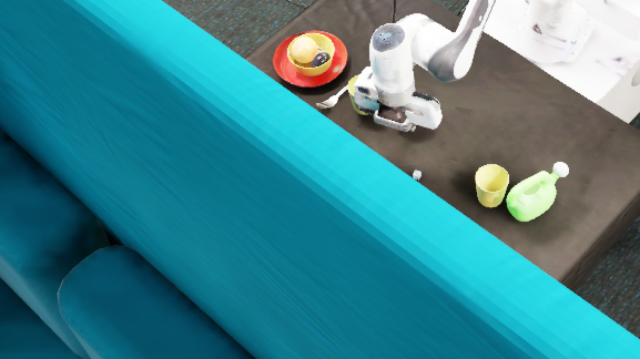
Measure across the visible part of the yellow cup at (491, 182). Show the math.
Real span ~ 9.6 cm
Edge pixels: (491, 164), (491, 206)
Span in the image = 206 - 164 = 42 px
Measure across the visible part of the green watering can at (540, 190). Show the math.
Real span ~ 15.2 cm
Edge pixels: (510, 211), (567, 173)
Span in the image = sqrt((567 - 510)**2 + (211 - 173)**2) = 69 px
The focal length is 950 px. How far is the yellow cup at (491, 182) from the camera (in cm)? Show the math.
Depth = focal length * real span / span in the image = 950 * 9.6 / 42 = 217.1 cm
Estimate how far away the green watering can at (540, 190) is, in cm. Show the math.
Depth = focal length * real span / span in the image = 950 * 15.2 / 69 = 209.3 cm
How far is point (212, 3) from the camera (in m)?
3.393
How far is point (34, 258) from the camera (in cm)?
174.6
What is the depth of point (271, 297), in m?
1.350
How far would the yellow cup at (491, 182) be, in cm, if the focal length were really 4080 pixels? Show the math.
Depth = focal length * real span / span in the image = 4080 * 9.6 / 42 = 932.6 cm
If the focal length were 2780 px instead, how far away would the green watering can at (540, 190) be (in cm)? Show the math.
Depth = focal length * real span / span in the image = 2780 * 15.2 / 69 = 612.4 cm
